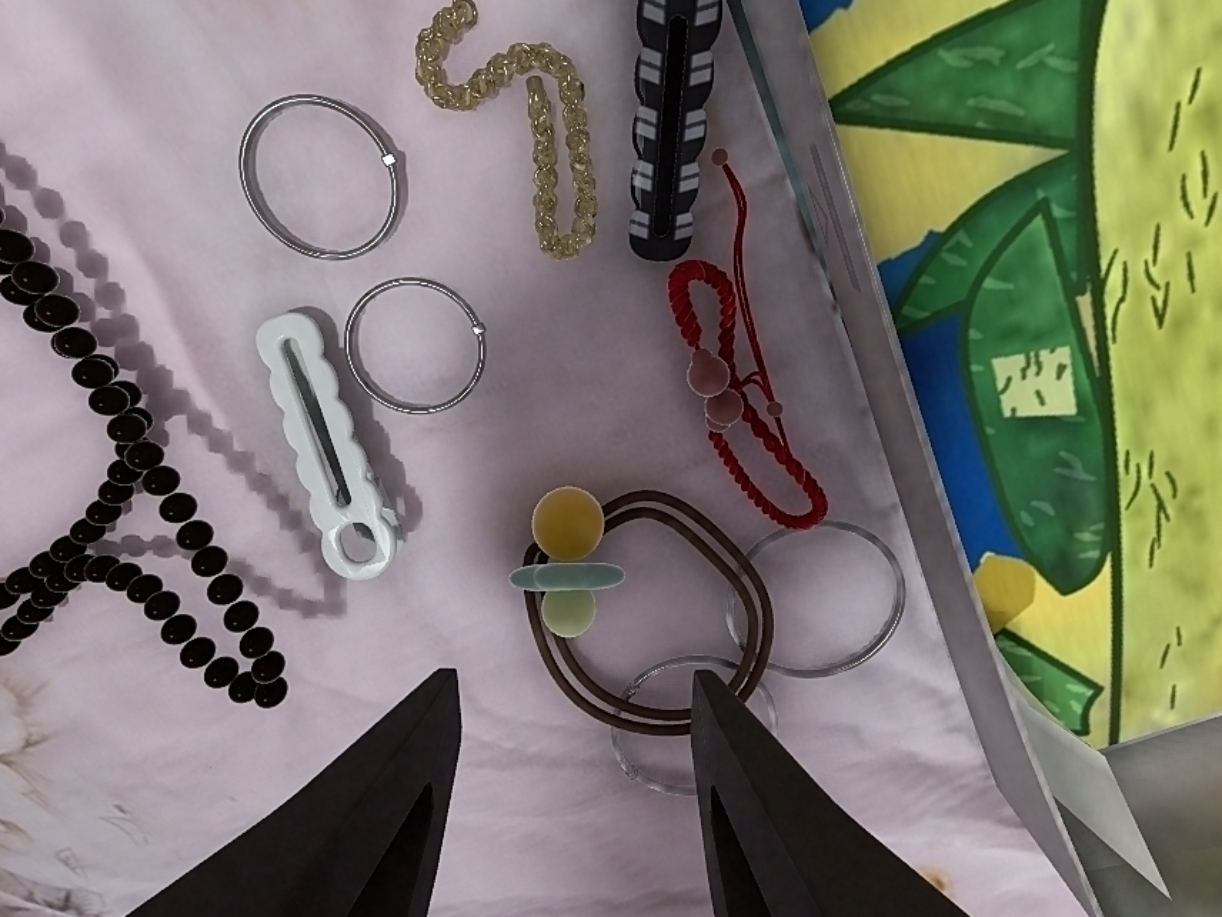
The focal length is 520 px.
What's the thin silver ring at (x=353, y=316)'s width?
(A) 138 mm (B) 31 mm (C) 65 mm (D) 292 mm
B
